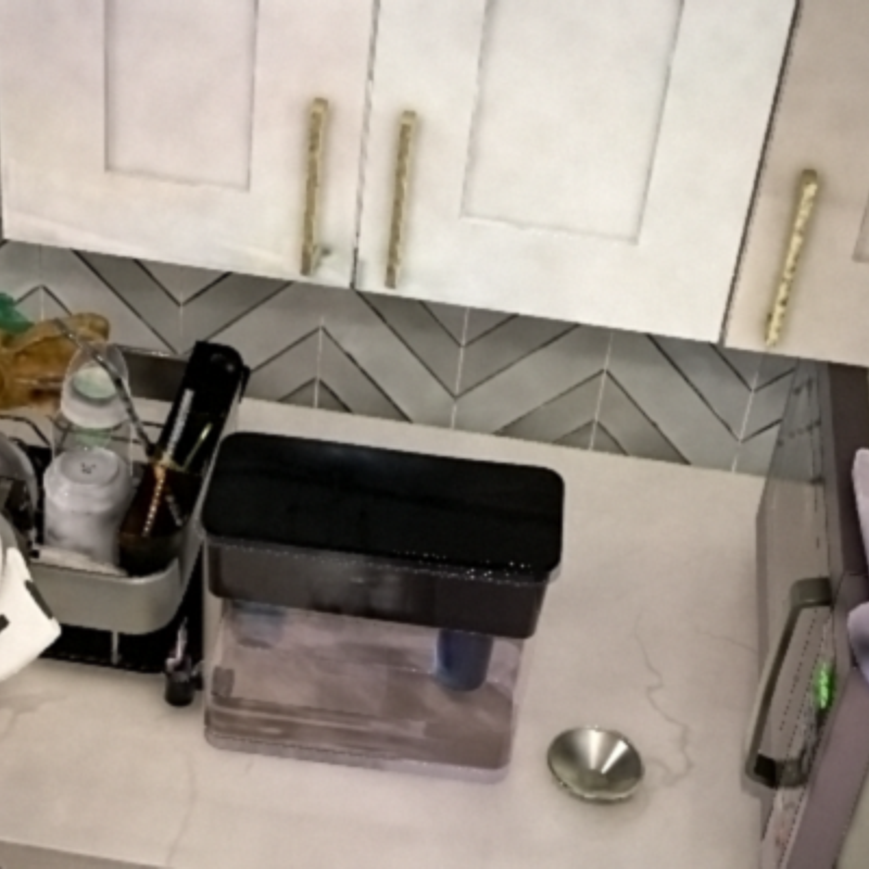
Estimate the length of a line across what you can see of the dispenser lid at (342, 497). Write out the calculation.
Real span ~ 28.5 cm
Endpoints: (209, 481), (562, 524)
Apparent span = sqrt((562 - 209)**2 + (524 - 481)**2) = 356 px
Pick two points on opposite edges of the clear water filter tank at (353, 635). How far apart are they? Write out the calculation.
Real span ~ 27.3 cm
Endpoints: (204, 597), (527, 680)
Apparent span = sqrt((527 - 204)**2 + (680 - 597)**2) = 333 px
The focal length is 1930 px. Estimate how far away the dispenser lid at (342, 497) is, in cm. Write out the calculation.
Depth = focal length * real span / apparent span = 1930 * 28.5 / 356 = 154.5 cm
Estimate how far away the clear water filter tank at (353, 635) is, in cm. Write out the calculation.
Depth = focal length * real span / apparent span = 1930 * 27.3 / 333 = 158.2 cm
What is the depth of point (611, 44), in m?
1.423
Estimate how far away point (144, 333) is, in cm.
203.9
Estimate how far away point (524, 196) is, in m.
1.510
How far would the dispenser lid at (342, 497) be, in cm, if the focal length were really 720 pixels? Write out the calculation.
Depth = focal length * real span / apparent span = 720 * 28.5 / 356 = 57.6 cm
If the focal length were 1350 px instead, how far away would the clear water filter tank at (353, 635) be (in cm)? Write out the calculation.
Depth = focal length * real span / apparent span = 1350 * 27.3 / 333 = 110.7 cm
